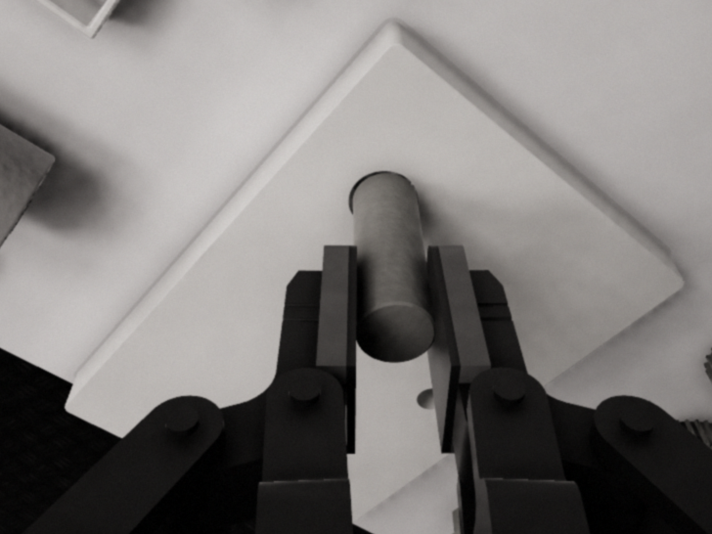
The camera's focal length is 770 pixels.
<question>Depth of the grey peg at (389, 315) from the viewer, in m? Format: JSON</question>
<answer>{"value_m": 0.145}</answer>
<question>Which object has the greater depth, the spot at (291, 523) or the spot at (318, 354)? Format: JSON</question>
<answer>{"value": "spot at (318, 354)"}</answer>
<question>Give me the direct distance from the spot at (260, 67) to the grey peg at (389, 315). Answer in m. Format: JSON</question>
<answer>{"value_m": 0.073}</answer>
<question>Find the depth of the spot at (705, 83). Answer in m. Format: JSON</question>
<answer>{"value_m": 0.185}</answer>
